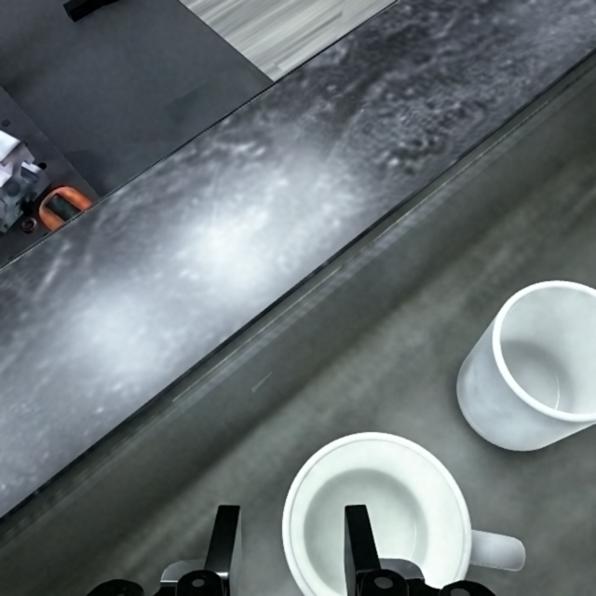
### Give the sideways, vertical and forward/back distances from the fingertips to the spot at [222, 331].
Left 1.0in; up 2.4in; forward 1.3in.

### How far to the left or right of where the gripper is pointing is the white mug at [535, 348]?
Right 5.7in.

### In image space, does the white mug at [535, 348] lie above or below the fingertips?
Above.

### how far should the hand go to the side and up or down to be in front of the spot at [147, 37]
Left 4.6in; up 9.6in.

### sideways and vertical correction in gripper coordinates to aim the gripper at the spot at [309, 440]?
Right 0.4in; down 1.0in.

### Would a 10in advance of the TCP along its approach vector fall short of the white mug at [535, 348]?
No.

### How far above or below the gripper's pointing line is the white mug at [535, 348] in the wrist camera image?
Up 1.1in.

